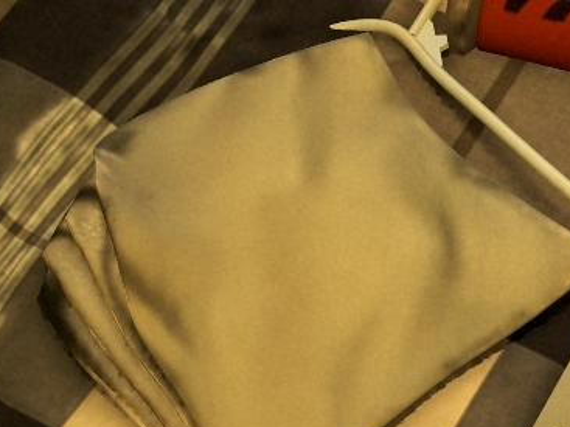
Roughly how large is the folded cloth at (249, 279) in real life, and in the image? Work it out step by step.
Actual size ≈ 20.3 cm
Opposite edges: (101, 387), (444, 140)
Size in pixels = √((444 - 101)² + (387 - 140)²) = 423 px
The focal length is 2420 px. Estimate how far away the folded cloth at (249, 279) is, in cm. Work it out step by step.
Depth = focal length × actual size / size in pixels = 2420 × 20.3 / 423 = 116.1 cm
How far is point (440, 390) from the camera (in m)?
1.12
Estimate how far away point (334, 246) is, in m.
1.13
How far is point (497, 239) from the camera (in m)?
1.14
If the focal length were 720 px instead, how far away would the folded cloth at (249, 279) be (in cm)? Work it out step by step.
Depth = focal length × actual size / size in pixels = 720 × 20.3 / 423 = 34.6 cm
